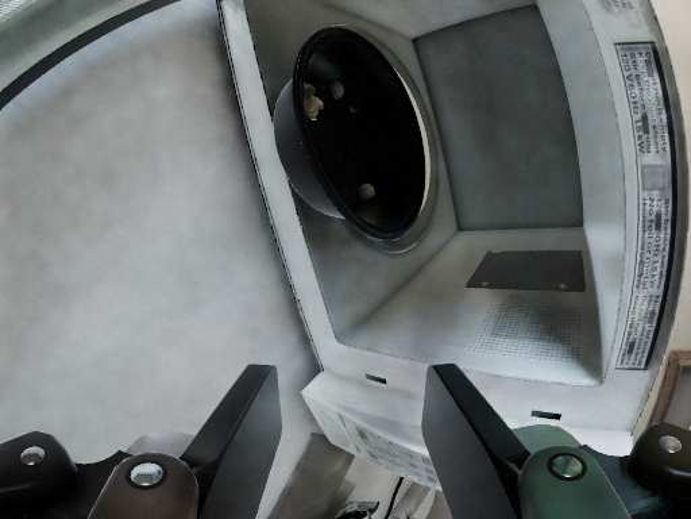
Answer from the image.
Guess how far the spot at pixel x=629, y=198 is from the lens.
94 mm.
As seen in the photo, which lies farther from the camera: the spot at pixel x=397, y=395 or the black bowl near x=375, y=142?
The black bowl near x=375, y=142.
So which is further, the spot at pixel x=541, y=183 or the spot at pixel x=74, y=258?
The spot at pixel x=541, y=183.
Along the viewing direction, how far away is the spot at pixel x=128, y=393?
174 mm.
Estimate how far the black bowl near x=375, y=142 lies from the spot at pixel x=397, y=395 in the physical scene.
250 mm.
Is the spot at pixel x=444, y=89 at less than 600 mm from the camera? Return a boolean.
True
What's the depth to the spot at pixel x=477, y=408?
46 mm.
